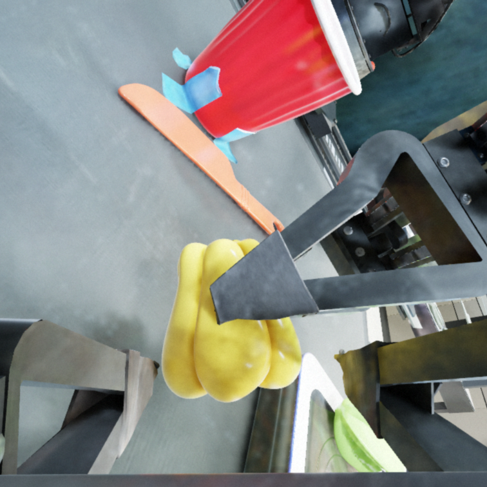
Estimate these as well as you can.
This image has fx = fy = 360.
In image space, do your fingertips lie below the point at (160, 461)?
no
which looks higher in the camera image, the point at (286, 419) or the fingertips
the fingertips
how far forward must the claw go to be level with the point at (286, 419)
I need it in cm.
approx. 7.3 cm
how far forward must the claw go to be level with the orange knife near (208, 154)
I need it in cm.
approx. 14.7 cm
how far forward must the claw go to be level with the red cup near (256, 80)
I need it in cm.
approx. 11.6 cm
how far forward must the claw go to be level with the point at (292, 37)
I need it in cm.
approx. 9.3 cm
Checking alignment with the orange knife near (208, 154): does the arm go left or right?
left
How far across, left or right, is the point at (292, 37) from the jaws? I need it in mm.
36 mm to the right
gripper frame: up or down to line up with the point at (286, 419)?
down
